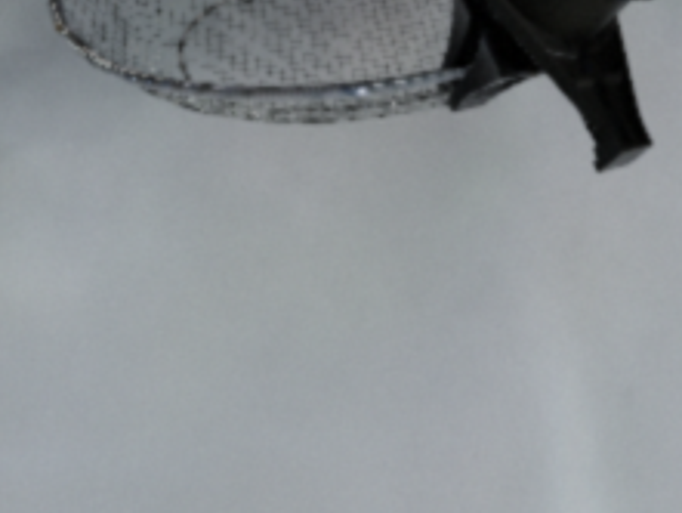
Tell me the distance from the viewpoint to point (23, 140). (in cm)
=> About 59.9cm.
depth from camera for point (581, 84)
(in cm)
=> Its depth is about 37.2cm.
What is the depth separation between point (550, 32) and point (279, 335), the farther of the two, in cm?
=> Approximately 16.6cm.
